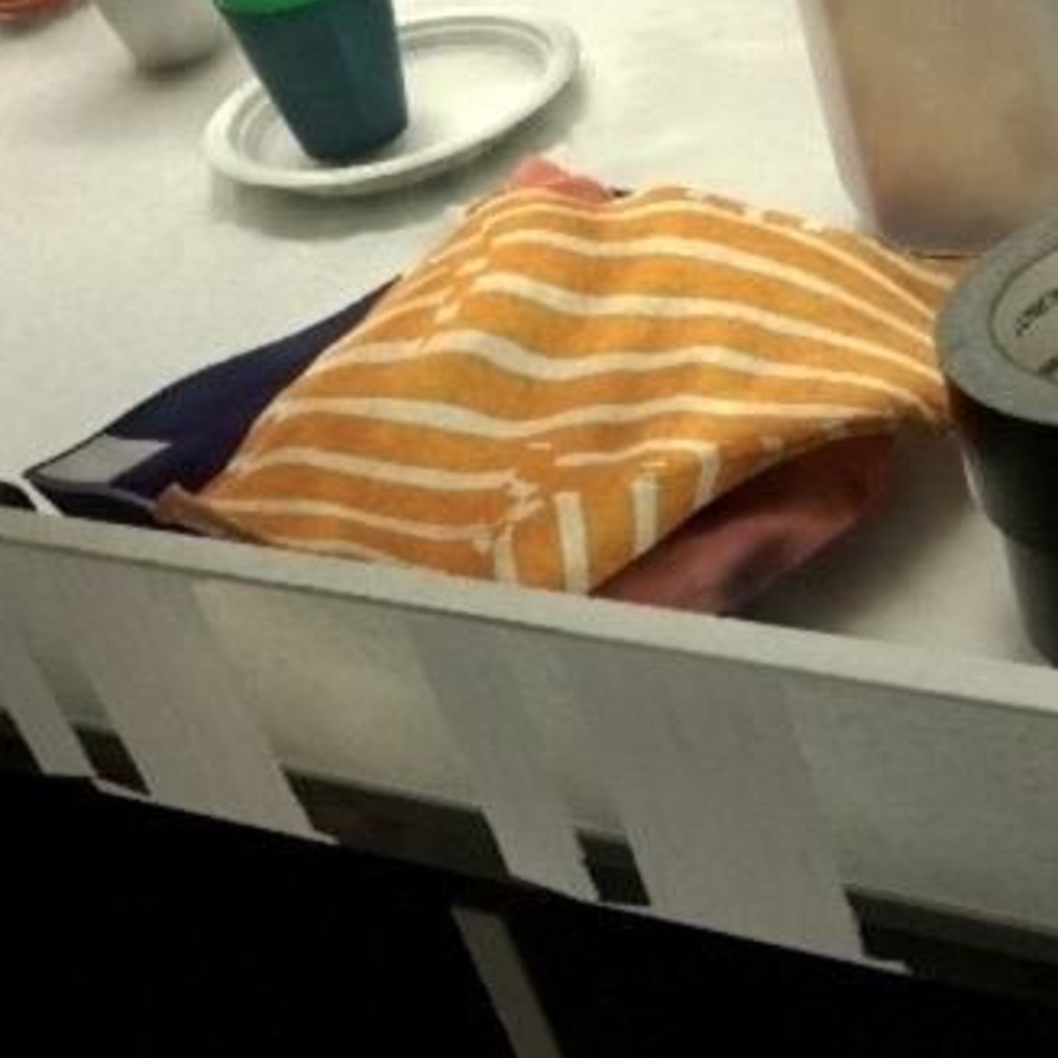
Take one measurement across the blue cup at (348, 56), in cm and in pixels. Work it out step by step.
Real span ≈ 6.3 cm
Edges: (262, 85), (397, 40)
Span in pixels = √((397 − 262)² + (85 − 40)²) = 142 px
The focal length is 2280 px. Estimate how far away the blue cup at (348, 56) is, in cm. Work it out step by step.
Distance from the camera = focal length × real span ÷ span in pixels = 2280 × 6.3 ÷ 142 = 101.2 cm
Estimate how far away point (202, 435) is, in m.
0.767
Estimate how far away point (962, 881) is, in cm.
59.3
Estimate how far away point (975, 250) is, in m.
0.849
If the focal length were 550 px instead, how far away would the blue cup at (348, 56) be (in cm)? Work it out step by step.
Distance from the camera = focal length × real span ÷ span in pixels = 550 × 6.3 ÷ 142 = 24.4 cm
